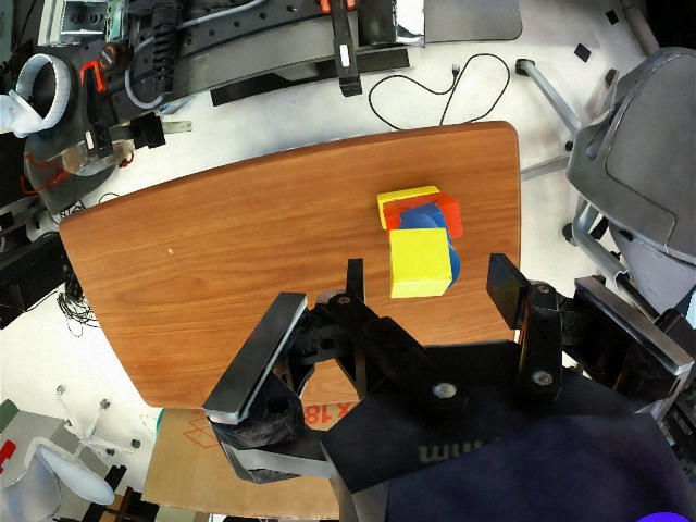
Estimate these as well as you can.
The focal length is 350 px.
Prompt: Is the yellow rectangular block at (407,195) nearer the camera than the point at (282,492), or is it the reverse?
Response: the yellow rectangular block at (407,195)

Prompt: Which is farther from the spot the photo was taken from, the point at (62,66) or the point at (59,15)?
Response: the point at (62,66)

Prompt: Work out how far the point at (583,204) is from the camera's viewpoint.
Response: 65.7 cm

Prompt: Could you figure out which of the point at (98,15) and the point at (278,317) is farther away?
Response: the point at (98,15)

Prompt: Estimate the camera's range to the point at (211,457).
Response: 44.1 cm

